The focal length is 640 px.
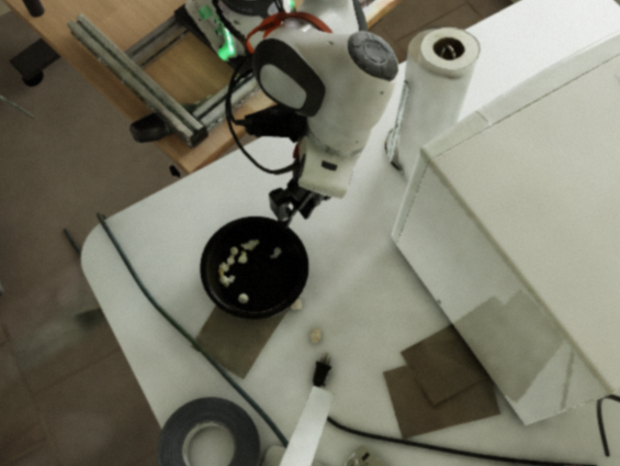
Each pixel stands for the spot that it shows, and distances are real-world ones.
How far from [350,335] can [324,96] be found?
0.45 m

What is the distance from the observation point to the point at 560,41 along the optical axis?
4.341 ft

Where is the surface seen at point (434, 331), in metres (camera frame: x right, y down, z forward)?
(0.207, 0.165, 1.080)

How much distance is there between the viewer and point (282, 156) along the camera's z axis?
1.21 meters

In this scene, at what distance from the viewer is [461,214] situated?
844 millimetres

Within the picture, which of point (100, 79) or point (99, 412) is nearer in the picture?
point (100, 79)

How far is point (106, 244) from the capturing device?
112.8cm

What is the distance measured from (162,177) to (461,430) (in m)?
1.32

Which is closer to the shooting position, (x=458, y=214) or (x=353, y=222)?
(x=458, y=214)

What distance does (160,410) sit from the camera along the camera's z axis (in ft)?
3.34

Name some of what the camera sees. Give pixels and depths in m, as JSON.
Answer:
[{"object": "dark green cord", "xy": [207, 355], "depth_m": 1.015}, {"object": "black bowl", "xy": [256, 275], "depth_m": 1.105}, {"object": "large white box", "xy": [542, 269], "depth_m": 0.792}, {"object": "dark grey tape roll", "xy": [179, 437], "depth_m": 0.956}, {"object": "brown rectangular sheet", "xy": [412, 406], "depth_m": 1.029}]

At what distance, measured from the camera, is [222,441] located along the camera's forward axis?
3.288 ft

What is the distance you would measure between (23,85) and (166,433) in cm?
163.4

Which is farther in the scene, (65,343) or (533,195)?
(65,343)

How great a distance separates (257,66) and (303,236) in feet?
1.35

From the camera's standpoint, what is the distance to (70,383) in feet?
5.79

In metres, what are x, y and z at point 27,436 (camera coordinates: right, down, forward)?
(-0.767, 0.554, 1.707)

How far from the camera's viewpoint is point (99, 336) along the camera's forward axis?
5.966 feet
